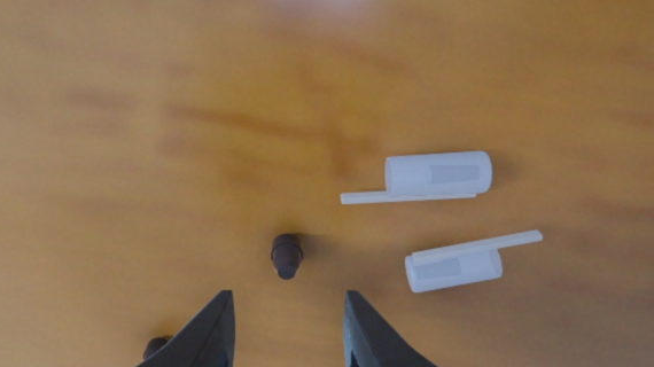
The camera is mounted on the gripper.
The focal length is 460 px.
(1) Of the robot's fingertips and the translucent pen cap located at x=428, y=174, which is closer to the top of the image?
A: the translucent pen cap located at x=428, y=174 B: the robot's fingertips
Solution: A: the translucent pen cap located at x=428, y=174
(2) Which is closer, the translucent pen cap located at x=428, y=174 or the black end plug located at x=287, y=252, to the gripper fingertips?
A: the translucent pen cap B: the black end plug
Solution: B: the black end plug
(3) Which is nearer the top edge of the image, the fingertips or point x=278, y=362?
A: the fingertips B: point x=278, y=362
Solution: A: the fingertips
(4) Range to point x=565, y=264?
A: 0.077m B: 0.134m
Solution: B: 0.134m
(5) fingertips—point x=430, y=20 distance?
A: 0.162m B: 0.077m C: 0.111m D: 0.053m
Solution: B: 0.077m
